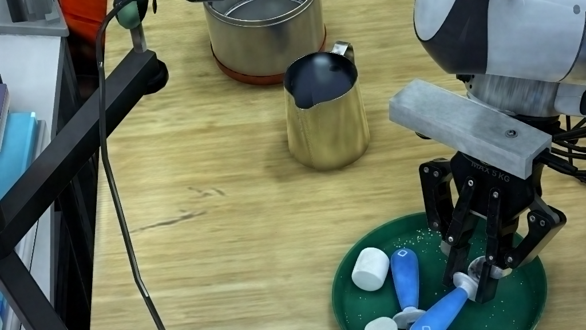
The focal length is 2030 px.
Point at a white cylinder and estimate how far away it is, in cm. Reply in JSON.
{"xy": [365, 265], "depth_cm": 176.9}
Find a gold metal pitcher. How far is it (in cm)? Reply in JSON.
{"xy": [336, 125], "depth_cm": 186.5}
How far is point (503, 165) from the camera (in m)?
1.58
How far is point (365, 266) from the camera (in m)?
1.77
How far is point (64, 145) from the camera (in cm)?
145.1
